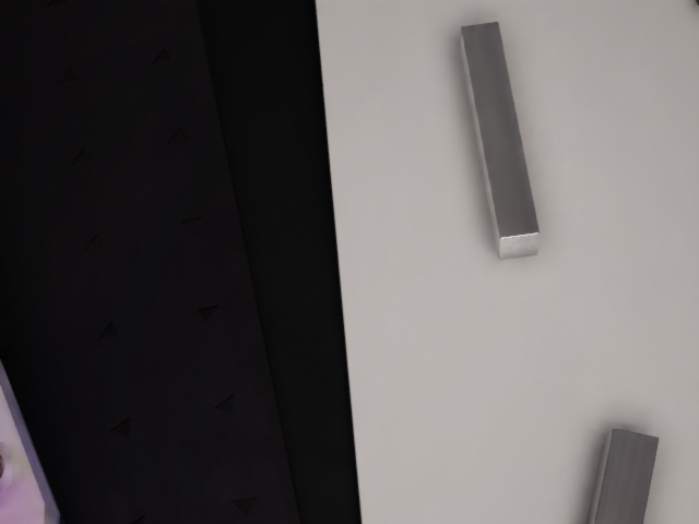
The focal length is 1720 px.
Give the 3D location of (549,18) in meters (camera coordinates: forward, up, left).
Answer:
(0.464, 0.066, -0.054)

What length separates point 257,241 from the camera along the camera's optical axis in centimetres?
44.5

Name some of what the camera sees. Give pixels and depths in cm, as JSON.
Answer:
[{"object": "metal bar", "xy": [632, 459], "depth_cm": 39.6}]

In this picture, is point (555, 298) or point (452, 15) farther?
point (452, 15)

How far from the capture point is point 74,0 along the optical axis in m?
0.469

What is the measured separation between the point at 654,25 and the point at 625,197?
5.3 centimetres

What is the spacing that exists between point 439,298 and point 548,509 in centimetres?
6.0

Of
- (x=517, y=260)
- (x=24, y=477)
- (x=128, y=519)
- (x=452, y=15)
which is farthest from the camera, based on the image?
(x=452, y=15)

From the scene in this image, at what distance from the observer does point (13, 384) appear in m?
0.421

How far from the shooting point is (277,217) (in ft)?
1.469

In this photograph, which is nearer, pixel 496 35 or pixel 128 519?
pixel 128 519

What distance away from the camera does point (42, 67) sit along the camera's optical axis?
460 mm

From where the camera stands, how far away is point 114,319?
1.399 ft

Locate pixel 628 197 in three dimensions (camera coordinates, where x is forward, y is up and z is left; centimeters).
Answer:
(43.9, 1.7, -7.1)

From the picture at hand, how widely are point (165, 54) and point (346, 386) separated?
0.345 feet

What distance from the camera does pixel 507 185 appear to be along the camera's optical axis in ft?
1.407

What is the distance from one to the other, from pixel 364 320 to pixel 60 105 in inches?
3.98

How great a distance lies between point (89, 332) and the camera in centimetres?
42.6
